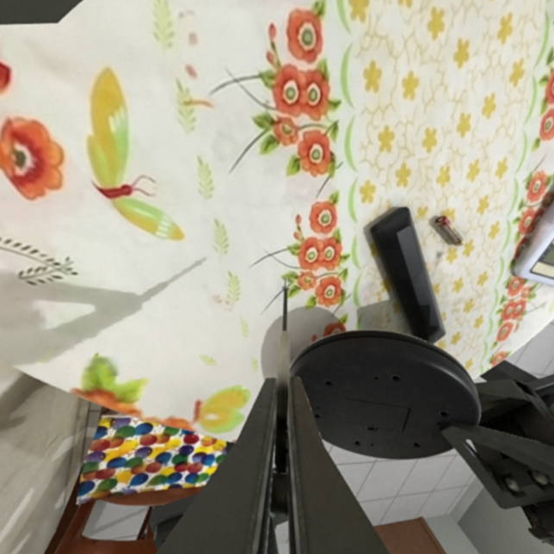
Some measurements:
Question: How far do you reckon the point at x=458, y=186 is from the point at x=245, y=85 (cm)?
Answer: 21.5

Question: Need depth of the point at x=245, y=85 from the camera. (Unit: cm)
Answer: 13.9

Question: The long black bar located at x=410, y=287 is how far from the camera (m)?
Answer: 0.212

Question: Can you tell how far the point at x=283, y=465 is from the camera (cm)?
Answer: 8.1

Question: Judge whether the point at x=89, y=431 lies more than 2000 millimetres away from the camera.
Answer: no

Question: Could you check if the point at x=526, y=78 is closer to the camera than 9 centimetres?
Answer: no

